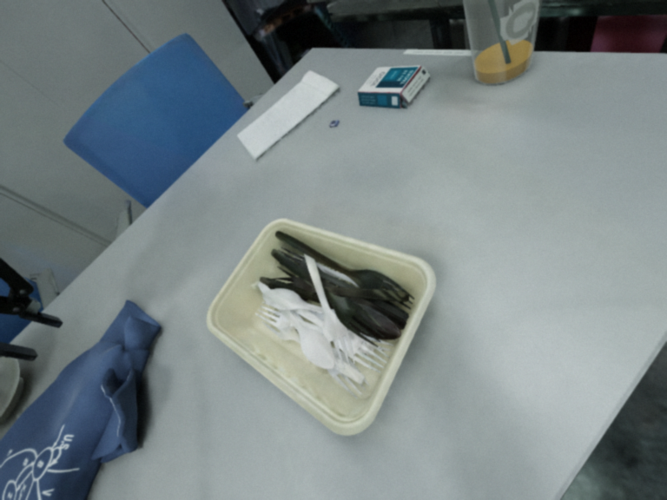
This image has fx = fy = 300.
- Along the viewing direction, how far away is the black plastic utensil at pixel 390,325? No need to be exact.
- I'd say 0.26 meters.
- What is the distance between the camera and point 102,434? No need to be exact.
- 0.34 meters, roughly.
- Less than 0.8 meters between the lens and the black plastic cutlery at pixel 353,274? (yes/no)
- yes
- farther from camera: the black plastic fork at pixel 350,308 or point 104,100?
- Point 104,100, by depth.
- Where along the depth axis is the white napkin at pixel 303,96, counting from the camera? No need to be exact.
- Looks like 0.61 meters.
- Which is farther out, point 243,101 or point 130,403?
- Point 243,101 is more distant.
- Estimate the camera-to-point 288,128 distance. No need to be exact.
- Close to 0.56 meters.
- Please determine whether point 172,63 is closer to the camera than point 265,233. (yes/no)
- no
